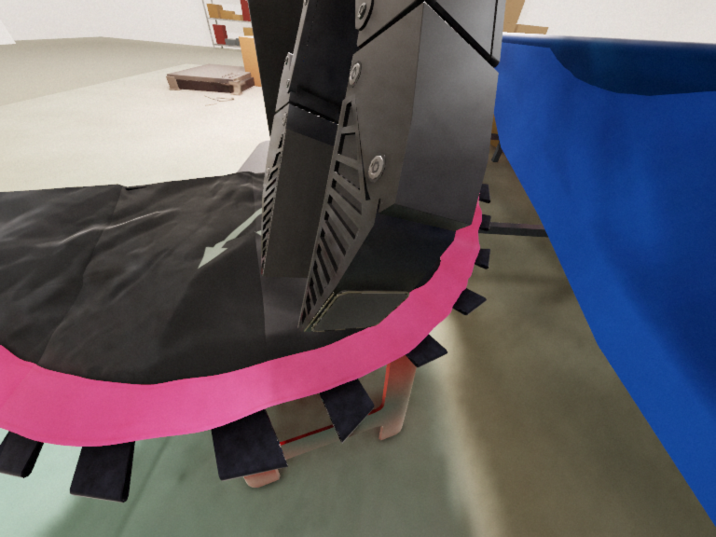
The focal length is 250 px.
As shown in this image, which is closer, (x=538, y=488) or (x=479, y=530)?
(x=479, y=530)

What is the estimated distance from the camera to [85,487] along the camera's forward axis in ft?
0.48

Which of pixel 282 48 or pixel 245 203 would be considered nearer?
pixel 245 203

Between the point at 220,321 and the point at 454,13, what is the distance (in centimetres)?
23.2

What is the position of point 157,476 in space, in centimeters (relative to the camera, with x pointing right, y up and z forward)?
(-42.0, -43.6, 52.6)

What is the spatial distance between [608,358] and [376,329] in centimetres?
20.1

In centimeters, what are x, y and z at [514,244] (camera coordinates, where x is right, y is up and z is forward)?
(75.6, 11.5, 121.9)

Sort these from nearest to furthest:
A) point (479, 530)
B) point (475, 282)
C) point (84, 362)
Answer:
point (84, 362), point (479, 530), point (475, 282)

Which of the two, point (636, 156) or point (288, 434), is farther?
point (288, 434)

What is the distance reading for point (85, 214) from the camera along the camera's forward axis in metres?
0.33

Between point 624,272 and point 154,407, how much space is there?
1.205 feet

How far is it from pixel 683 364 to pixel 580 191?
16.7 centimetres

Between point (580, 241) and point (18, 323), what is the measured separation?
20.99 inches

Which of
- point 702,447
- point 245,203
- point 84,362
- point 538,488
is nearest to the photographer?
point 702,447

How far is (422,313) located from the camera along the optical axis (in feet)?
0.81

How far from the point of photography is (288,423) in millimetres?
612

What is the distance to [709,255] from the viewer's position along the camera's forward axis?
0.16 m

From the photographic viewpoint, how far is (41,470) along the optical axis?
0.52 m

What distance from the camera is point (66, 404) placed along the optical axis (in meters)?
0.17

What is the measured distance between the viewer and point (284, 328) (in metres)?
0.21

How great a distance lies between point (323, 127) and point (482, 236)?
1306 mm

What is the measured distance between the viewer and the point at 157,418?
15.7 centimetres

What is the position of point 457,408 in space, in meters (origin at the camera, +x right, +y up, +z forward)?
(0.262, -0.370, 0.665)
